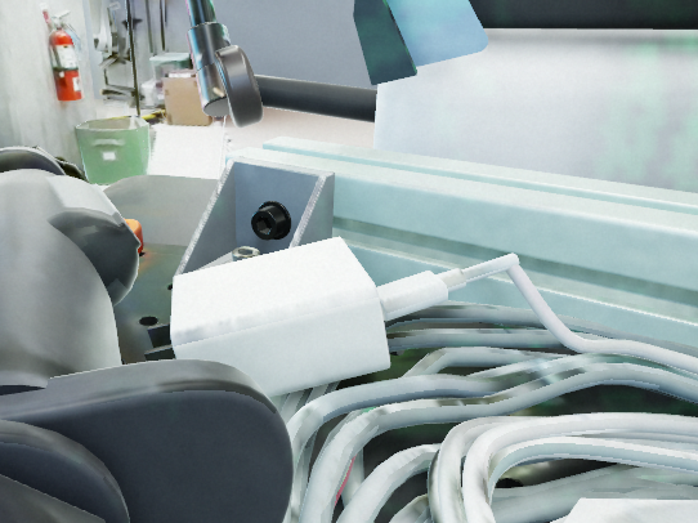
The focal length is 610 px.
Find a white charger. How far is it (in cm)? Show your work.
Pixel: (291, 342)
Opposite edges: (144, 355), (379, 298)
Size in pixels = √((379 − 144)² + (355 − 298)²) = 242 px
True size ≈ 5.8 cm
Distance = focal length × true size ÷ size in pixels = 610 × 5.8 ÷ 242 = 14.6 cm
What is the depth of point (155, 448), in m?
0.06
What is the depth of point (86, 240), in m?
0.12
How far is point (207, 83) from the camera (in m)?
0.41
